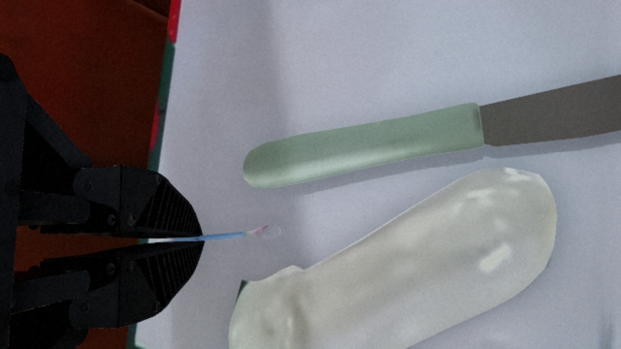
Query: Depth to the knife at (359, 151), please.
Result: Around 137 mm.
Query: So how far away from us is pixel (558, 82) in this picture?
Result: Roughly 112 mm from the viewpoint.
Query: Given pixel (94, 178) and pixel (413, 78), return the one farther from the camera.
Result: Pixel (413, 78).
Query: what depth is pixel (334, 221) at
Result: The camera is 151 mm from pixel (334, 221).
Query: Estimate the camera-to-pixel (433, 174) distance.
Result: 131 mm.
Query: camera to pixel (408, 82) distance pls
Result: That's 139 mm.
